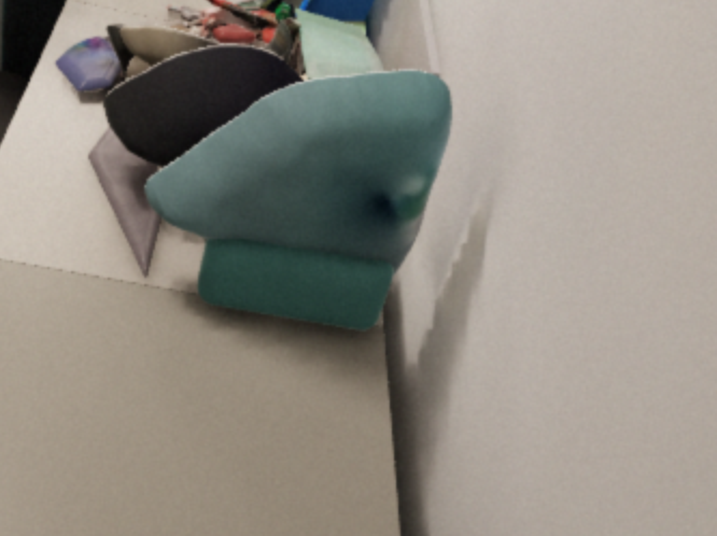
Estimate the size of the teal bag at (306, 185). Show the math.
Real span ≈ 33.3 cm
Edges: (172, 162), (425, 206)
Span in pixels = √((425 − 172)² + (206 − 162)²) = 257 px
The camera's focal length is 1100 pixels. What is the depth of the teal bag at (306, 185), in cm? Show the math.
Distance from the camera = focal length × real span ÷ span in pixels = 1100 × 33.3 ÷ 257 = 142.5 cm
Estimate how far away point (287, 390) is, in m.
1.39
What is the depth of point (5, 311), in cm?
139.4
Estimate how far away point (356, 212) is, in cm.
140.0
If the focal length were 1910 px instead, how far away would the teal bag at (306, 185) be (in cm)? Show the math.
Distance from the camera = focal length × real span ÷ span in pixels = 1910 × 33.3 ÷ 257 = 247.5 cm
